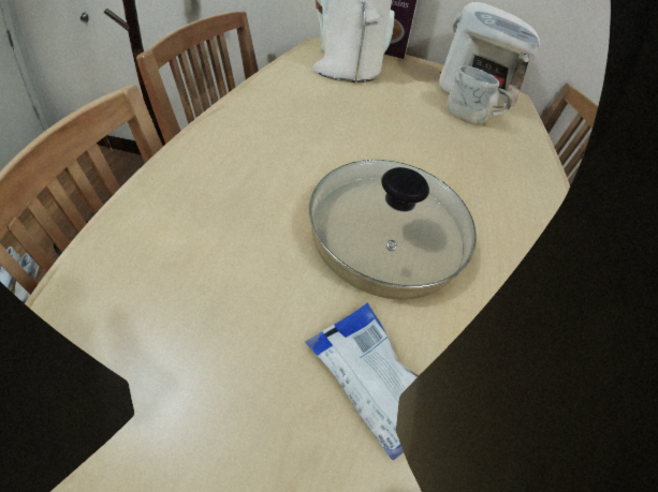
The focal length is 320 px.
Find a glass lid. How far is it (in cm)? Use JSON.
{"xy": [380, 226], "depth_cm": 33.4}
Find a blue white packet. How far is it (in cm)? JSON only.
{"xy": [380, 383], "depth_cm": 25.5}
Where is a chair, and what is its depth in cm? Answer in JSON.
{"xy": [151, 64], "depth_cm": 58.2}
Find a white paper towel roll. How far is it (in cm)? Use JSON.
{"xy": [348, 9], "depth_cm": 55.9}
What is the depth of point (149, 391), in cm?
25.2
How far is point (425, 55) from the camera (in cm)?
87.1
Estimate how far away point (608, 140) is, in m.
0.017
